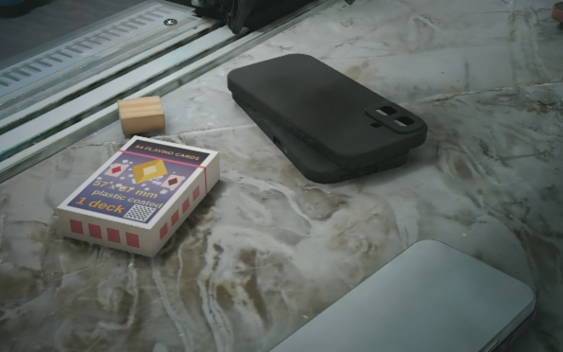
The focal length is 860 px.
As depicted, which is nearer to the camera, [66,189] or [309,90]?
[66,189]

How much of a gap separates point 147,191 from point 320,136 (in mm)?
120

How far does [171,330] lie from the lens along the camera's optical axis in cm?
42.6

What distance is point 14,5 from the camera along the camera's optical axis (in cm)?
82.2

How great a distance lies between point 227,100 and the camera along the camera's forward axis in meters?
0.645

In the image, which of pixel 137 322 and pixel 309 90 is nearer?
pixel 137 322

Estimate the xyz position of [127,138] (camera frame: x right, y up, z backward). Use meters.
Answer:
(-0.107, 0.026, -0.597)

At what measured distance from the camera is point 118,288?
0.455 meters

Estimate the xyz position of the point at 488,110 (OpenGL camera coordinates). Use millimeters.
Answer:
(151, 48, -626)

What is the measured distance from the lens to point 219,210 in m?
0.517

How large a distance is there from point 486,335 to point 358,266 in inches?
3.63

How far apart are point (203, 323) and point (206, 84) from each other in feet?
0.922

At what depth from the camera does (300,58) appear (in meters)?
0.654

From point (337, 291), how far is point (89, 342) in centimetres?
12.9

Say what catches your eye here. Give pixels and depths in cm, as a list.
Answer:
- light wooden block (130, 118): 59.2 cm

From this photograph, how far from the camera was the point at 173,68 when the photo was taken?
27.43 inches

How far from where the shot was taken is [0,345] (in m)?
0.417

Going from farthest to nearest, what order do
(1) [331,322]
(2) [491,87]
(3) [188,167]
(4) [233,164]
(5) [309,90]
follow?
(2) [491,87] → (5) [309,90] → (4) [233,164] → (3) [188,167] → (1) [331,322]
